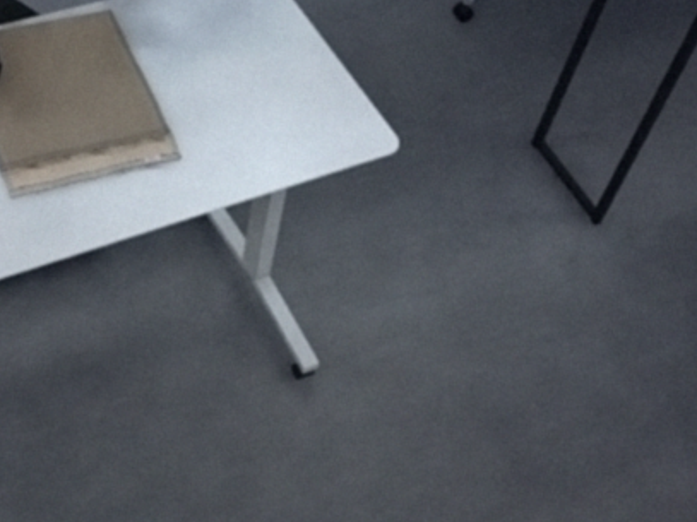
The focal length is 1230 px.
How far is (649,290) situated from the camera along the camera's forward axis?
10.993ft

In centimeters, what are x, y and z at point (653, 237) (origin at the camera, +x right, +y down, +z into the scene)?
(84.7, -6.7, 347.4)

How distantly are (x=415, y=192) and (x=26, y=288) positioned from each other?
110.0 centimetres

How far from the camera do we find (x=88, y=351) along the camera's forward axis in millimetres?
2905

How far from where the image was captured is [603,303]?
129.59 inches

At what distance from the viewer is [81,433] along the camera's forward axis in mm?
2769

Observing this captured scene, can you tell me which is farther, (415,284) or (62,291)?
(415,284)

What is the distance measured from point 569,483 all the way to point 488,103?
1.255m

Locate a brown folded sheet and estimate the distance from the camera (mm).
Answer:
[60,93], 2313 mm

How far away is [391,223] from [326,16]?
833 mm

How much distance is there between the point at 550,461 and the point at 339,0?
1.659 m

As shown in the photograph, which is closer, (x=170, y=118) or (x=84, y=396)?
(x=170, y=118)

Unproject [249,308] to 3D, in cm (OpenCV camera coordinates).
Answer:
(-24.9, 12.0, 306.9)

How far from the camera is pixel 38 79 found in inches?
91.54

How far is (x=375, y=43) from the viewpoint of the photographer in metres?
3.767

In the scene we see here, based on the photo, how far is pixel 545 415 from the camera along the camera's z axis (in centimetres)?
303.9

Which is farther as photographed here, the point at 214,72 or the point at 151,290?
the point at 151,290

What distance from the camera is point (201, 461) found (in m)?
2.784
